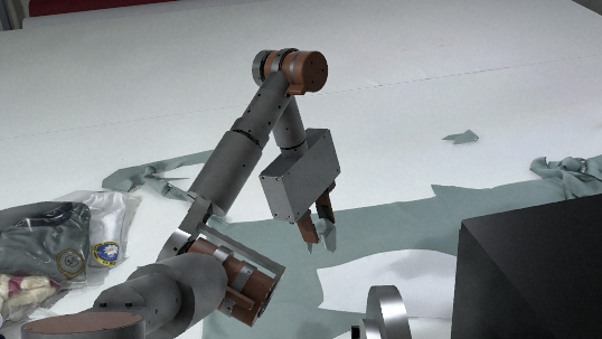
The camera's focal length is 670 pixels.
Where along the depth axis is the bagged cream garment at pixel (30, 292), counting from the camera? A rough figure will do. Tell me briefly. About 46 inches.
Where along the depth axis is the long grey fabric strip at pixel (141, 172), counting from the camera? A rough figure will do. Tell me briefly. About 62 inches.
Where along the depth axis is the bagged grey garment at pixel (10, 242), counting from the camera? A rough figure will do. Tell me briefly. About 48 inches.
Where along the depth axis is point (76, 220), counting from the camera? A rough figure will do. Tell me briefly. About 53 inches.
Where along the depth axis is point (501, 333), counting from the camera? A rough figure will do. Tell me briefly. About 18 inches.
Where along the depth axis is point (367, 227), counting from the camera? A rough figure will do. Tell me briefly. About 53 inches.
Say whether point (232, 312) is located less than 80 inches from the camera that shot this. (Y/N) Y
Estimate how far from the lens point (282, 209) is. A rough figure will do. Tell me briefly. Somewhere near 40 inches.
